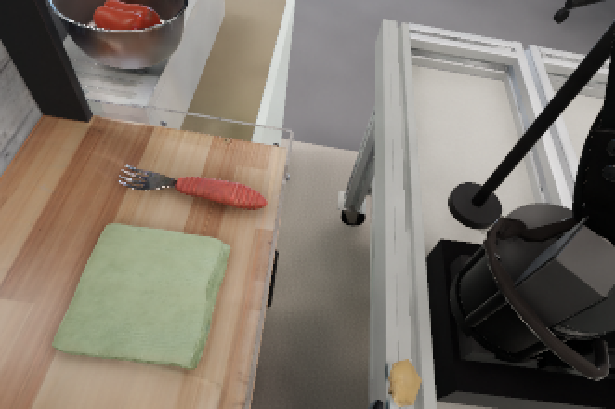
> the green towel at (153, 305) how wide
Just about 4.0 inches.
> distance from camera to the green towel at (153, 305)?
11.9 inches from the camera.
